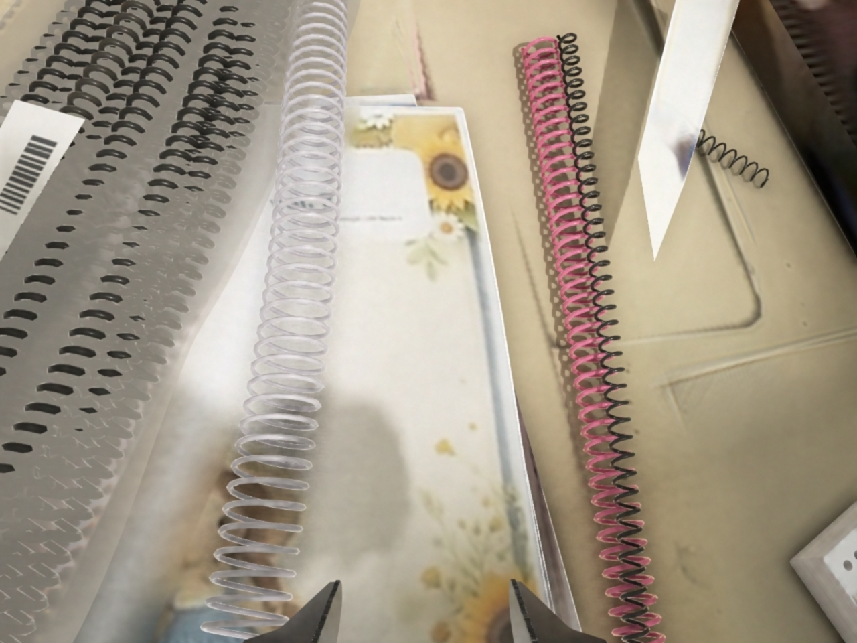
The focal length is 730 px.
Please give the three-axis offset from the jaws to the black coil @ (706, 140). I need it in millimeters. 124 mm to the right, then 113 mm up, then 184 mm forward
distance from camera to the clear coil @ (262, 591), in millimeters? 206 mm
to get to the white strip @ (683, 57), which way does the gripper go and how far on each axis
I need it in millimeters. 104 mm to the right, then 144 mm up, then 158 mm forward
left or right of the jaws: the long black coil @ (631, 491) right
Tell me if the clear coil @ (262, 591) is further right than the fingers. (Y/N) N
how should u move the fingers to reach the long pink coil @ (560, 132) (side, height, depth)
I need it in millimeters. 54 mm to the right, then 114 mm up, then 155 mm forward
quick check: the spot at pixel (493, 387) left or right of the tool tip right
Which of these is nearer to the robot's fingertips: the spot at pixel (375, 114) or the spot at pixel (355, 419)? the spot at pixel (355, 419)
